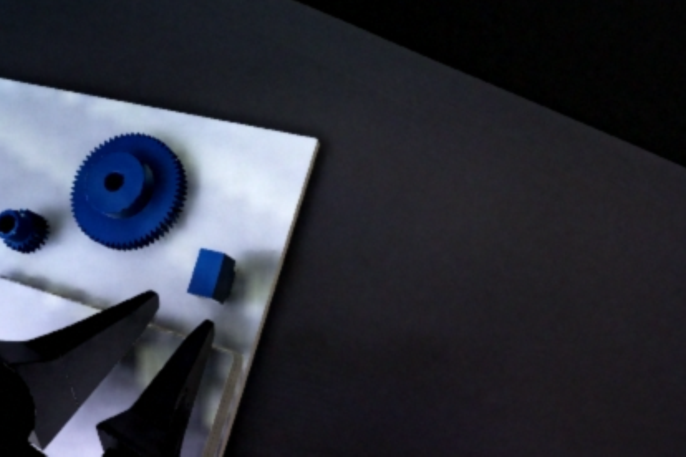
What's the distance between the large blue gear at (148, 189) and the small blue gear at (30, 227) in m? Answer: 0.070 meters
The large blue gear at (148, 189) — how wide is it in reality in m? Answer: 0.063 meters
